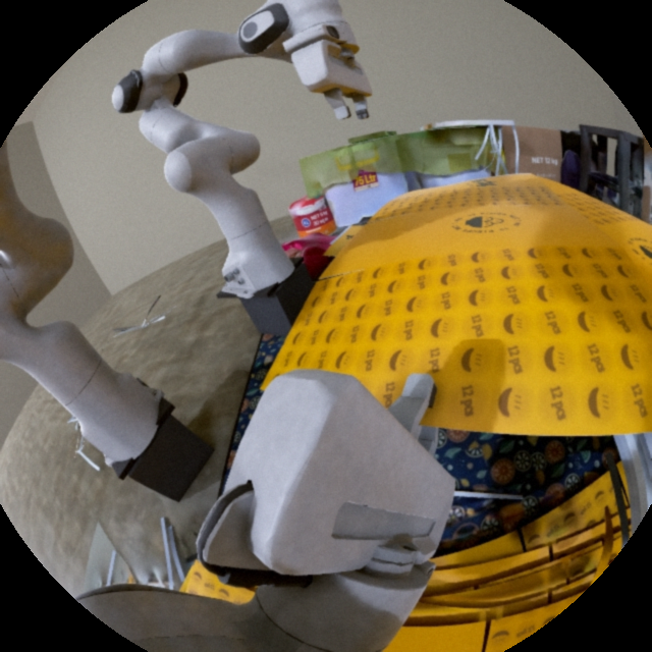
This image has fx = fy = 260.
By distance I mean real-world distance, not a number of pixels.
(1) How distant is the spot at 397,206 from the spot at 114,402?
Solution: 64.8 centimetres
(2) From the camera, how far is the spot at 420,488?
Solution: 11.7 centimetres
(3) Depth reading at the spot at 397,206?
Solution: 50.1 centimetres
